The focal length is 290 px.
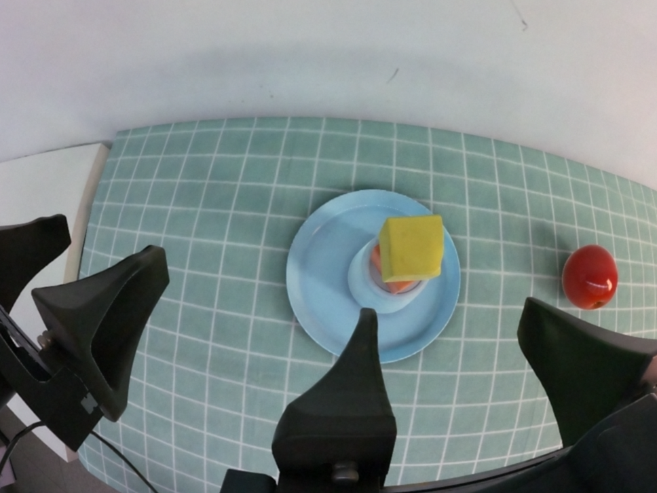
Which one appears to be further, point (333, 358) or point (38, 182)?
point (38, 182)

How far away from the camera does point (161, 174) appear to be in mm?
352

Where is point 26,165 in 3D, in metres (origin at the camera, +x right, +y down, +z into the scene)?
(-0.739, -0.196, 0.405)

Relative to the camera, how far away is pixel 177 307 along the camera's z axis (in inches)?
12.19

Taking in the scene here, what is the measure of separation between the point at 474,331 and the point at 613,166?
385 millimetres

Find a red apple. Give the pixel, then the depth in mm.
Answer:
[584,265], 236 mm

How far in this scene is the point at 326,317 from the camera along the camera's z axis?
0.962 feet

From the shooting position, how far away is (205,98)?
320mm

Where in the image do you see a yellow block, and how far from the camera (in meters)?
(403, 242), 0.154 meters

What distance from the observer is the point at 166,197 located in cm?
34.3

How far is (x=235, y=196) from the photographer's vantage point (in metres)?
0.336

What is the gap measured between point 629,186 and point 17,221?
124.8 cm

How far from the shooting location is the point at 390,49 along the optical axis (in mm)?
229

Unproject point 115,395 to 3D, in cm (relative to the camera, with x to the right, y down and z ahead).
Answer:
(-7.5, 5.2, 7.2)

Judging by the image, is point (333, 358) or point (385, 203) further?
point (385, 203)

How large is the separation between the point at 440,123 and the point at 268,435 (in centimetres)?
43.2

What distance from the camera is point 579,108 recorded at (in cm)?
22.5

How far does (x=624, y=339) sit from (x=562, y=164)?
40.5cm

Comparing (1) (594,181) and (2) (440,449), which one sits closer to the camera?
(2) (440,449)
